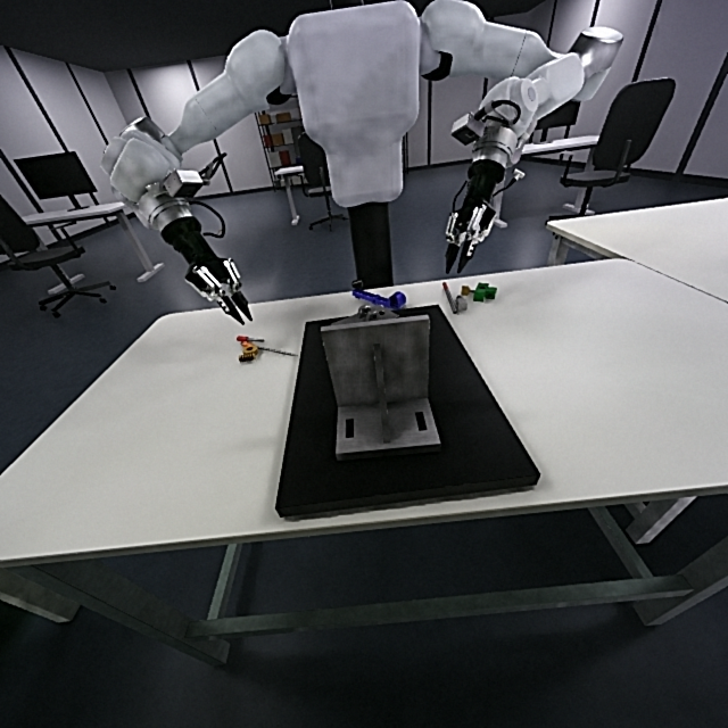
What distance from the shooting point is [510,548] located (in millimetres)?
920

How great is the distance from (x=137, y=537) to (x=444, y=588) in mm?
836

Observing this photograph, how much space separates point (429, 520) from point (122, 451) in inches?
17.07

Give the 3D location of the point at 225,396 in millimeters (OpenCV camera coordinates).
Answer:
(-231, 54, 509)

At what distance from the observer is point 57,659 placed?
83.0 centimetres

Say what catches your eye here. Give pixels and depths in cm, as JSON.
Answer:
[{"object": "bracket", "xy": [373, 389], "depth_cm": 39.0}, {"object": "rocker", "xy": [390, 302], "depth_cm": 67.2}]

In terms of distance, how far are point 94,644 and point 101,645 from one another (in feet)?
0.074

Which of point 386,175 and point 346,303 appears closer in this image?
point 346,303

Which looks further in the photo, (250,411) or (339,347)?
(250,411)

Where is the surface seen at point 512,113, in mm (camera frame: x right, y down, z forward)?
(261, -440, 535)

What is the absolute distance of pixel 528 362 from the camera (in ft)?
1.618

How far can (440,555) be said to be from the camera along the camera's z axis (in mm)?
926

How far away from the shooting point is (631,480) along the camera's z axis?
0.324 meters

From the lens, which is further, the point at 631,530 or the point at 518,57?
the point at 631,530

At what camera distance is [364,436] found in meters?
0.364

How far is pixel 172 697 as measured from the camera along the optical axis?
746mm

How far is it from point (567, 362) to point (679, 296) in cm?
34.6

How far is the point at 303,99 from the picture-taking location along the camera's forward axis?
729mm
